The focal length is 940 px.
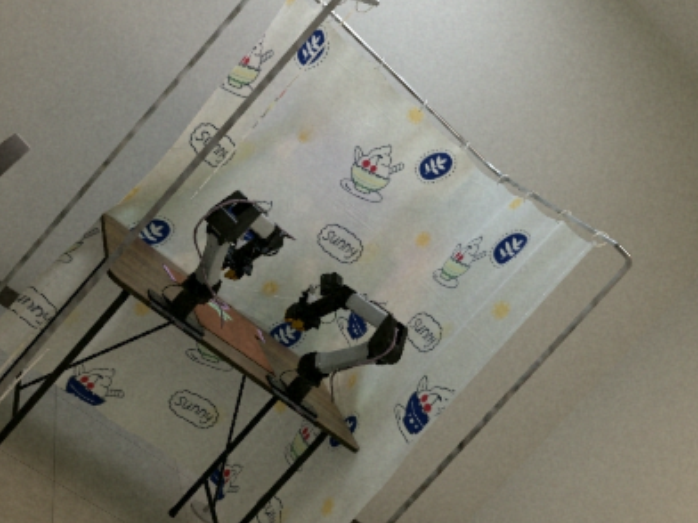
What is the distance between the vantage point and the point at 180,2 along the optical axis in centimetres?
367.3

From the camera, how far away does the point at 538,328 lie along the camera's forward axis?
465.6cm

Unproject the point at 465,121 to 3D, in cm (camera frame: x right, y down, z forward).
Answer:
(51.8, -62.1, 417.7)

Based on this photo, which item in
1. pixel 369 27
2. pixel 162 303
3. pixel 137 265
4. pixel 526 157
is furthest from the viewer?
pixel 526 157

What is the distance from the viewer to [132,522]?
3.174 m

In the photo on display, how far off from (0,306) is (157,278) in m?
1.306

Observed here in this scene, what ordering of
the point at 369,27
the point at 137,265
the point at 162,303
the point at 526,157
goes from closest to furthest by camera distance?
1. the point at 162,303
2. the point at 137,265
3. the point at 369,27
4. the point at 526,157

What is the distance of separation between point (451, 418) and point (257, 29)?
7.027ft

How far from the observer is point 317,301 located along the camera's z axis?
2.951 meters

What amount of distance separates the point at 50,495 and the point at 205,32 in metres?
1.874

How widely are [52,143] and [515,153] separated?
2028mm

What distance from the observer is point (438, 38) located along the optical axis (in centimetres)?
401.2

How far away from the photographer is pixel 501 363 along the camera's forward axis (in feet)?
15.310

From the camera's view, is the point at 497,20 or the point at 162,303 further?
the point at 497,20

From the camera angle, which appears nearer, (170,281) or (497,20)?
(170,281)

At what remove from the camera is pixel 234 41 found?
3780 millimetres

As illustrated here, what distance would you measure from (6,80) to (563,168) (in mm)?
2470

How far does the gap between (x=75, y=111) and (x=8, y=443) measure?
1381mm

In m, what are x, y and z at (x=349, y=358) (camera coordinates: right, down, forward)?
(0.003, 0.287, 2.773)

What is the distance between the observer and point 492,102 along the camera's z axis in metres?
4.180

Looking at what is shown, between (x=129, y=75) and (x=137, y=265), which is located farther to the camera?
(x=129, y=75)

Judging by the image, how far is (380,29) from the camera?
12.889 ft

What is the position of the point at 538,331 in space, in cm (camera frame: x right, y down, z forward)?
(93.8, 34.8, 466.3)
